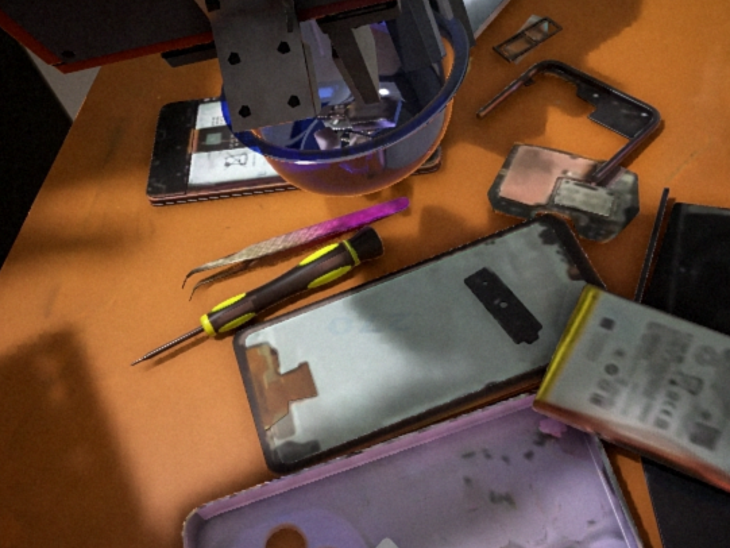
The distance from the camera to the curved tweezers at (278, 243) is 42.1 cm.
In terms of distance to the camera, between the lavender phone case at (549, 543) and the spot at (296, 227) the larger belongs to the spot at (296, 227).
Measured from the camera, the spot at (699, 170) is 41.3 cm away.
